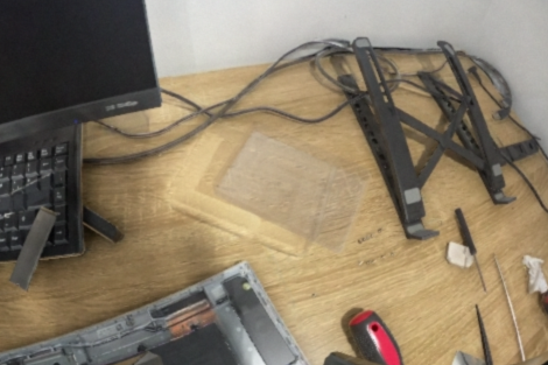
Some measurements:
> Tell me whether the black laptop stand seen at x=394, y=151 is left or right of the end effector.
Right.
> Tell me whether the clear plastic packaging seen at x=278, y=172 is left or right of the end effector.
Right.
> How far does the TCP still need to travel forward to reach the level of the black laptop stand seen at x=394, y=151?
20.8 cm.
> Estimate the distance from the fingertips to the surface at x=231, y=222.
19.0 cm.
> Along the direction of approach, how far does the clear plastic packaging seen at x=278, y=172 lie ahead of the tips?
22.6 cm.
